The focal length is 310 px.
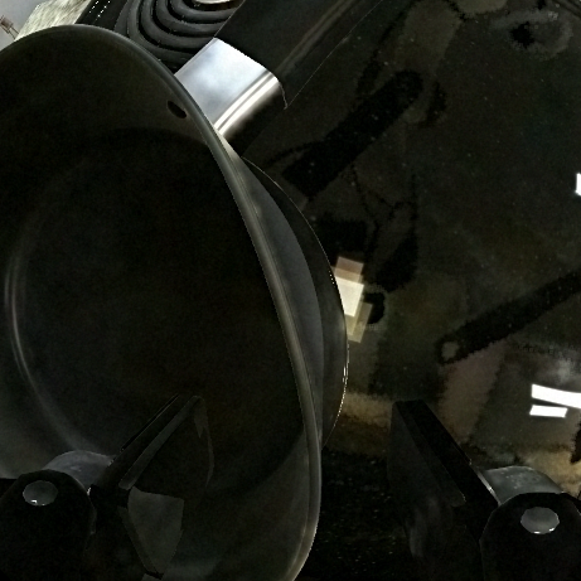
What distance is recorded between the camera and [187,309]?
13.6cm

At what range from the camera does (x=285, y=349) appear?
0.436 feet

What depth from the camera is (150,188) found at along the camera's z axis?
13.4cm

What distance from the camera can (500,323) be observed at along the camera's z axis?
139 mm

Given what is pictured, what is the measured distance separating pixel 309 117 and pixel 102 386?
182 mm

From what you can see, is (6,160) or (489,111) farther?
(489,111)

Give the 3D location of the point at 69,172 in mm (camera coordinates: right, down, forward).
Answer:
(-127, -61, 136)

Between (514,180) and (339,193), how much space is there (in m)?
0.10

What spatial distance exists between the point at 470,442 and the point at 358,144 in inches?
7.06

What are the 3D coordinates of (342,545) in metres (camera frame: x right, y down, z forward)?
(0.030, 0.175, 0.160)

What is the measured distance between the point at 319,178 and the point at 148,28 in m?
0.16

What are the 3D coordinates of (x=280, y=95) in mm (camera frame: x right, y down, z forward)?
(-4, -52, 71)

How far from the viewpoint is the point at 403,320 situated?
144 mm

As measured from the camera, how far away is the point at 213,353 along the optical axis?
13.7 cm

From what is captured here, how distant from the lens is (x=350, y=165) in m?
0.14

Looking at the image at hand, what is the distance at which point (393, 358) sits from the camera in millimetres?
146

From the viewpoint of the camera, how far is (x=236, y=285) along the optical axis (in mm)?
133

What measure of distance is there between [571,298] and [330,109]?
0.593ft

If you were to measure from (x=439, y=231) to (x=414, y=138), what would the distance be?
0.05m

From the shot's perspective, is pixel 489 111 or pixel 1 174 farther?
pixel 489 111
